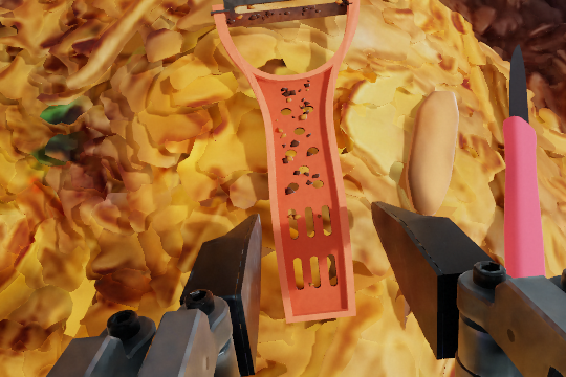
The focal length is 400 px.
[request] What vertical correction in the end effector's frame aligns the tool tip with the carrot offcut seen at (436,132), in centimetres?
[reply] 2.4 centimeters up
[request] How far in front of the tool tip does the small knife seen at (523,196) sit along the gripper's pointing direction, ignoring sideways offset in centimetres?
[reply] 3.0 centimeters
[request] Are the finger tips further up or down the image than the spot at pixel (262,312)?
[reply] up
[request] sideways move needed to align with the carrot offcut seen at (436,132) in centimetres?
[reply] 4.8 centimeters right
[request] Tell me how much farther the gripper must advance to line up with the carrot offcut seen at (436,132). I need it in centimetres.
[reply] 2.6 centimeters
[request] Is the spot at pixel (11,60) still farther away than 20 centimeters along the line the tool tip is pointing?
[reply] no
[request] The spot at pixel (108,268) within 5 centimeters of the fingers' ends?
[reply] no
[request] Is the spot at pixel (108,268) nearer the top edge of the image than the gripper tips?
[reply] no
